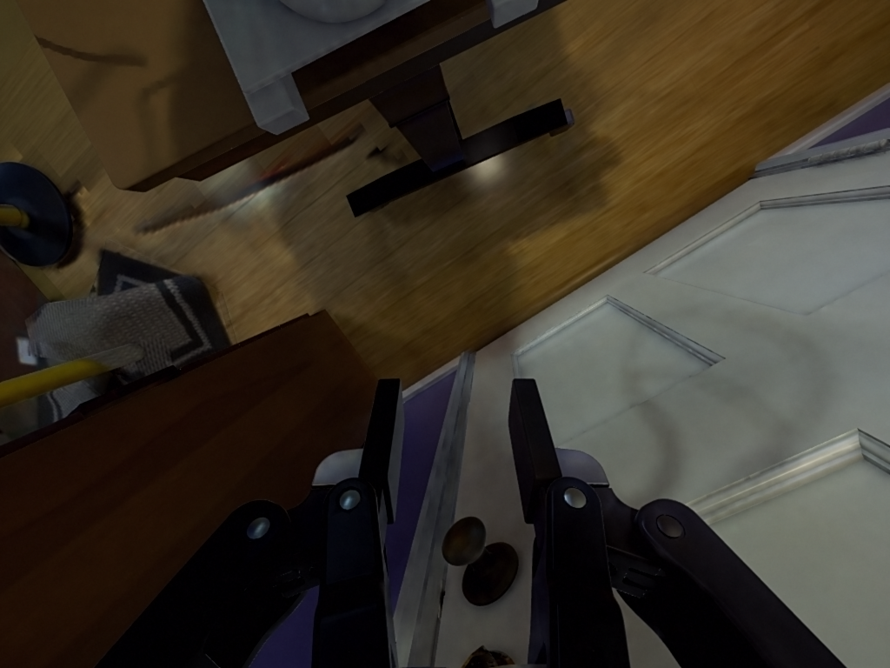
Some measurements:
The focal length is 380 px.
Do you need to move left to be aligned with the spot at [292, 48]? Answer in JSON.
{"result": true}
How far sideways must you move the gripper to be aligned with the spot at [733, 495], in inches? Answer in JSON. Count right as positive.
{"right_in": 9.3}
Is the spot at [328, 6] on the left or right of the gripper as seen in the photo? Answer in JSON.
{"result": "left"}
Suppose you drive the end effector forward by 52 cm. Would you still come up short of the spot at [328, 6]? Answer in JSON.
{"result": false}
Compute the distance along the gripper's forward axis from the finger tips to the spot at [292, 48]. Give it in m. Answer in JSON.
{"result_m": 0.298}
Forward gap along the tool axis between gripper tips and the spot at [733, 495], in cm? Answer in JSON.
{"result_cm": 9.3}
